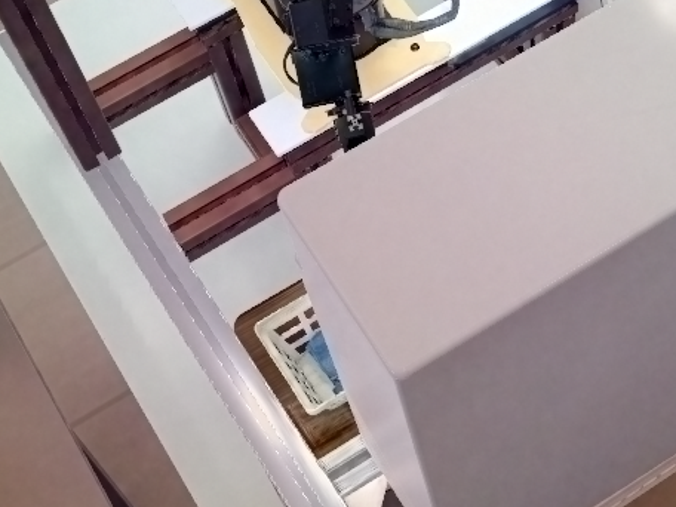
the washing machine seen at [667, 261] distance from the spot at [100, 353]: 62.4 inches
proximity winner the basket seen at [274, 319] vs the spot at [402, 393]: the spot at [402, 393]
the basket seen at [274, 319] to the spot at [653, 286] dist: 18.7 inches
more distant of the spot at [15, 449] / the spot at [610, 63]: the spot at [15, 449]
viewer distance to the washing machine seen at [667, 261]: 37.1 inches
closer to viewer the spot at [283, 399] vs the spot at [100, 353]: the spot at [283, 399]
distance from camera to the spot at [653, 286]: 37.8 inches
